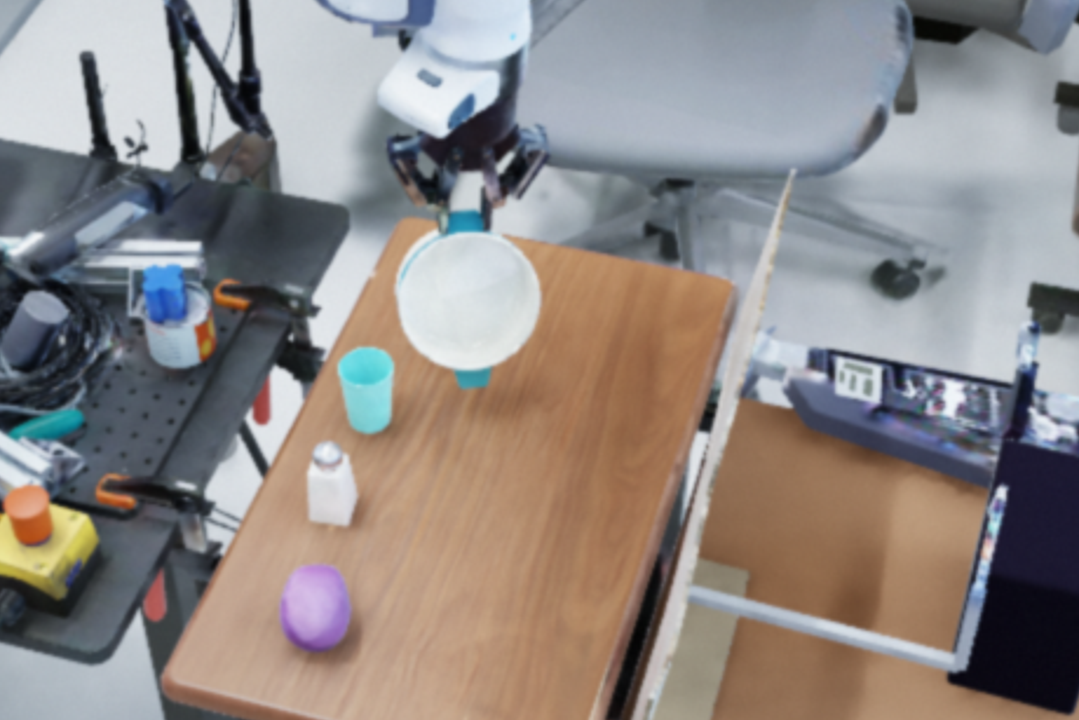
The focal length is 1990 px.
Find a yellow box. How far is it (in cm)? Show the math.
Pixel: (52, 540)
Edge pixels: (3, 616), (65, 509)
Apparent span = sqrt((65 - 3)^2 + (616 - 509)^2) = 124 px
Physical span: about 10.3 cm
Depth = focal length * physical span / apparent span = 1990 * 10.3 / 124 = 165.3 cm
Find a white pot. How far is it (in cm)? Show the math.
Pixel: (477, 317)
Edge pixels: (413, 248), (520, 349)
Apparent span = sqrt((520 - 413)^2 + (349 - 248)^2) = 147 px
Physical span: about 13.0 cm
Depth = focal length * physical span / apparent span = 1990 * 13.0 / 147 = 176.0 cm
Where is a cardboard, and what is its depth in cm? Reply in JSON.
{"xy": [688, 646], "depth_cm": 175.2}
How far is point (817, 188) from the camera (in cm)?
322.1
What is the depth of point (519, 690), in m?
1.58
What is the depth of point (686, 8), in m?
2.71
